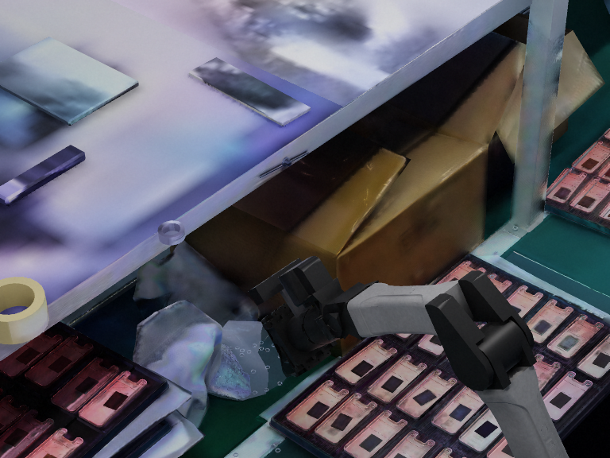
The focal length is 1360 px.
Please tell me the depth of the black work tray at pixel (425, 425) as seen from the camera.
Around 6.7 ft.
What is the distance between the flat rectangular panel at pixel (61, 86) and the point at (465, 273), measured point to point?
Around 2.5 ft.
Tell me the distance between the camera and the dark purple bar at pixel (70, 161).
Around 5.8 ft.
What's the range from the camera to the flat rectangular panel at pixel (61, 86)?
Around 6.3 ft.
What depth would a depth sensor at the camera report for the point at (561, 235)?
Around 7.8 ft.
